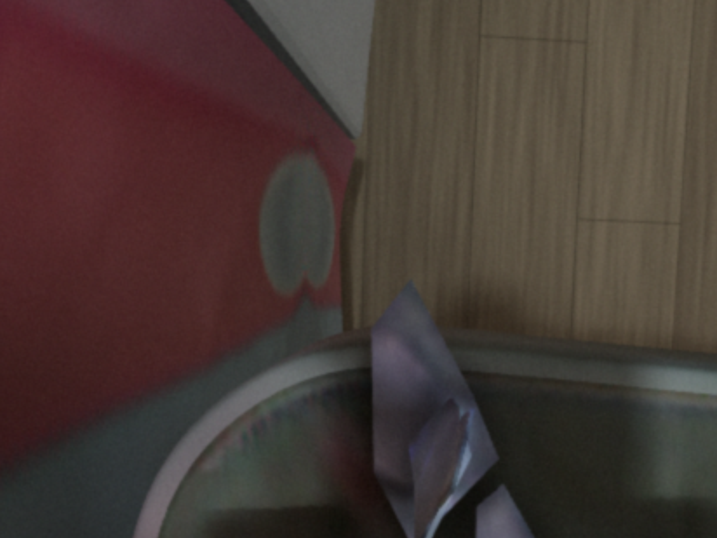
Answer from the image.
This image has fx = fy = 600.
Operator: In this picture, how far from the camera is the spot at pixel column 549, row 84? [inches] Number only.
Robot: 32.4
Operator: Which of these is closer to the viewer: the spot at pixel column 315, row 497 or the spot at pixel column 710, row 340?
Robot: spot at pixel column 315, row 497
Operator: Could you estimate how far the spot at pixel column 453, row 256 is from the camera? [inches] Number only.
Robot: 33.4
